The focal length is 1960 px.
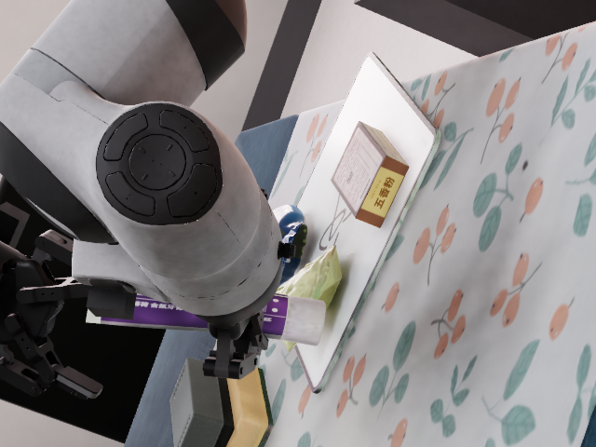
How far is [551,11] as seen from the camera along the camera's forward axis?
181.6cm

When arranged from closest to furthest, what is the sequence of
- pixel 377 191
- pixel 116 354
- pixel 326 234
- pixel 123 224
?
1. pixel 123 224
2. pixel 377 191
3. pixel 326 234
4. pixel 116 354

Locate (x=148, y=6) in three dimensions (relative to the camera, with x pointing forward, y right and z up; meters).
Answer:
(1.143, -0.087, 0.127)

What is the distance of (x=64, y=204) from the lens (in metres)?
1.134

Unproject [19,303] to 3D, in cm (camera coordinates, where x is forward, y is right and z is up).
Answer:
(169.8, -24.2, -6.9)

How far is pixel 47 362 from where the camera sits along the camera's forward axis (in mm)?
1704

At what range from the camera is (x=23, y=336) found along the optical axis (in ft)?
5.570

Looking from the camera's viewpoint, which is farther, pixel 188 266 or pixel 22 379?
pixel 22 379

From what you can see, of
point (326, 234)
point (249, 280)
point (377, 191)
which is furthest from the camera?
point (326, 234)

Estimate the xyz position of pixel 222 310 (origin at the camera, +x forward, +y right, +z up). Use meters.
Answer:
(1.222, -0.047, -0.054)

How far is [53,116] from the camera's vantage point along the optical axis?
3.684ft

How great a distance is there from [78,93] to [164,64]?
5.6 cm

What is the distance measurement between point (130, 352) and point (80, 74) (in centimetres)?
213.7

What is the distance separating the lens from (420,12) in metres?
1.856

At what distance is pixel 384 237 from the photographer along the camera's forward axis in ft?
4.971

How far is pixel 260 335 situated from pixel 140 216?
0.299 metres

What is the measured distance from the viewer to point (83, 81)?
1.139 m

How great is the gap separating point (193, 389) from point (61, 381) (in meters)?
0.130

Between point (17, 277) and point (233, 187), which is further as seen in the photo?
point (17, 277)

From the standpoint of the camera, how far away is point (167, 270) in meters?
1.134

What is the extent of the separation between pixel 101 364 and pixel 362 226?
67.29 inches

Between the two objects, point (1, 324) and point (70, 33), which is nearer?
point (70, 33)

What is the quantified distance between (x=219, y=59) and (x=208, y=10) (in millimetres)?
34
